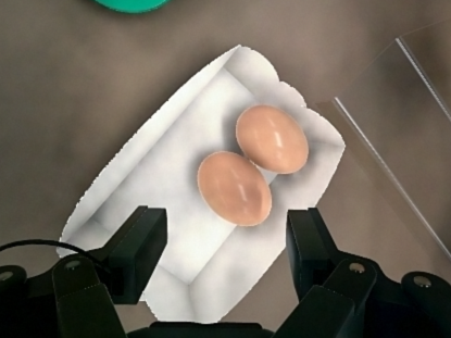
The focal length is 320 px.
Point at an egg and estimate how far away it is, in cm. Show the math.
Location: (247, 204)
Edge pixels: (204, 158), (264, 219)
Size in the image = sqrt((264 - 204)**2 + (219 - 158)**2) = 86 px
Real size ~ 5.8 cm
Distance from the camera = focal length * real size / size in the image = 320 * 5.8 / 86 = 21.6 cm
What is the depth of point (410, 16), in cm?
27.9
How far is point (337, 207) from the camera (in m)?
0.269
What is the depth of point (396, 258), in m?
0.288
